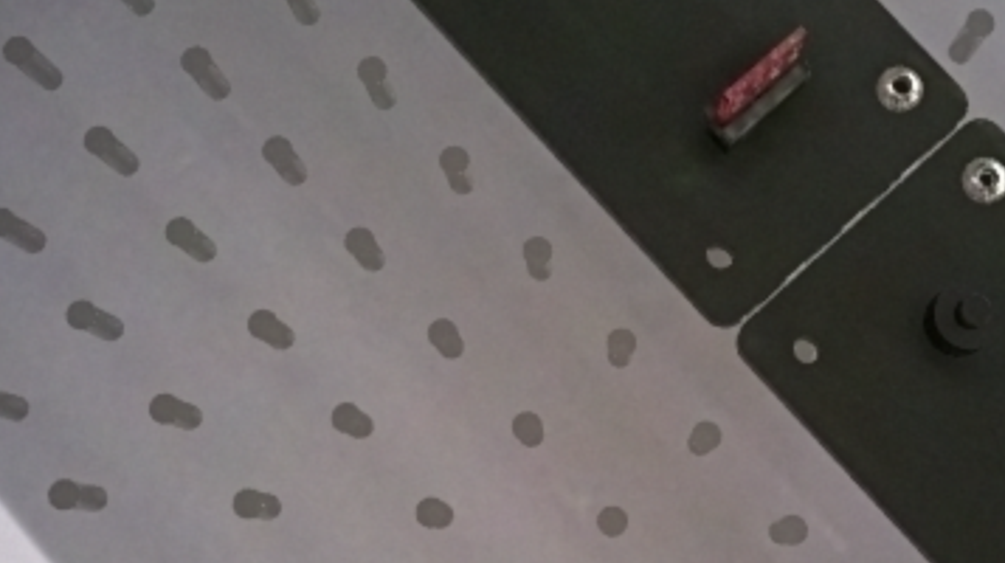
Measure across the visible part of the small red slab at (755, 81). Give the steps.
Physical span ~ 2.1 cm
Edges: (718, 114), (805, 38)
Span in the image = sqrt((805 - 718)**2 + (114 - 38)**2) = 116 px
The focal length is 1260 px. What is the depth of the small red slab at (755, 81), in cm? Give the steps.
Distance = focal length * physical span / span in the image = 1260 * 2.1 / 116 = 22.8 cm
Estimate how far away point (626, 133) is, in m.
0.25
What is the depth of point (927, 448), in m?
0.24
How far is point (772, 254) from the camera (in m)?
0.25
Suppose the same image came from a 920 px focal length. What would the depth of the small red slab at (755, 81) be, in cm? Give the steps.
Distance = focal length * physical span / span in the image = 920 * 2.1 / 116 = 16.7 cm
